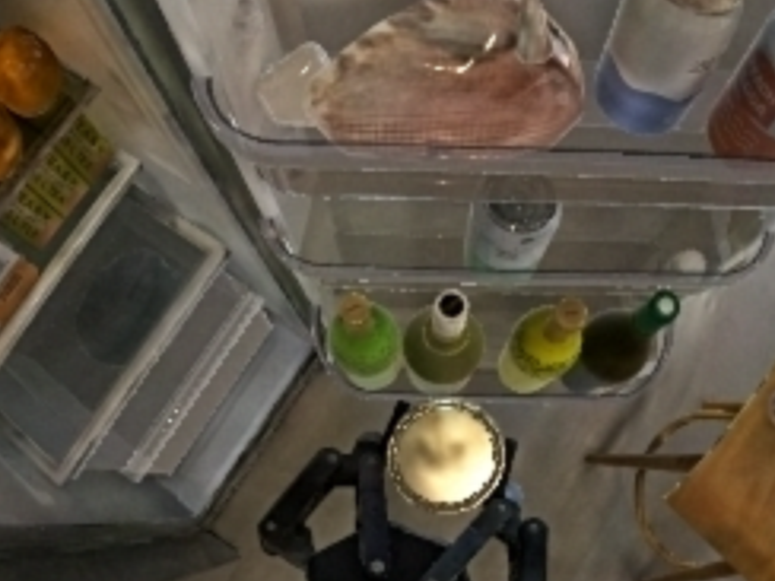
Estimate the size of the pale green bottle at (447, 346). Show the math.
True span: about 8.3 cm
Edge pixels: (414, 314), (473, 372)
Apparent span = sqrt((473 - 414)^2 + (372 - 314)^2) = 83 px
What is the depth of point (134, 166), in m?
0.777
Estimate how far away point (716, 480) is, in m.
0.730
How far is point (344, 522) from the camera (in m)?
1.277
